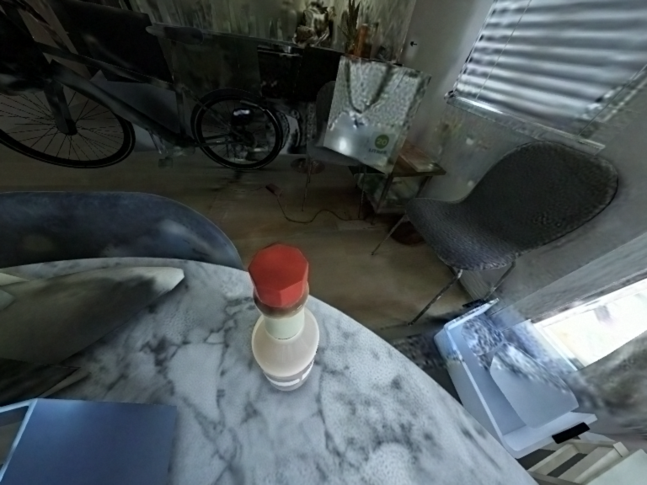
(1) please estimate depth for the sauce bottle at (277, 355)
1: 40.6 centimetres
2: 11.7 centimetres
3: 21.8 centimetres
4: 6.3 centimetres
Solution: 2
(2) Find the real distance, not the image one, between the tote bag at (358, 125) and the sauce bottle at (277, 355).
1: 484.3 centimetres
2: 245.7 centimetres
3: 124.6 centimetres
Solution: 3
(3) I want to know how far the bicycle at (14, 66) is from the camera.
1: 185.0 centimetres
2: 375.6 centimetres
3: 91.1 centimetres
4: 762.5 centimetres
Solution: 3
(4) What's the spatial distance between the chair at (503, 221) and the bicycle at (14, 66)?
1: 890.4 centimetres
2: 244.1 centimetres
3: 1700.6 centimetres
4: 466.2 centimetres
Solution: 2
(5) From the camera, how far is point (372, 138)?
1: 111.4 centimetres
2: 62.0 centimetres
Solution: 1
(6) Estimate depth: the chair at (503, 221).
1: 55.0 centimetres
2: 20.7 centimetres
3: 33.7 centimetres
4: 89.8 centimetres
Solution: 4
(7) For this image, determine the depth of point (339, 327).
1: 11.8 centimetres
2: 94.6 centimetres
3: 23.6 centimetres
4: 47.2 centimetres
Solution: 3
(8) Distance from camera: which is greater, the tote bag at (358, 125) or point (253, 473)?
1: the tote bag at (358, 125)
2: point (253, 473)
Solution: 1
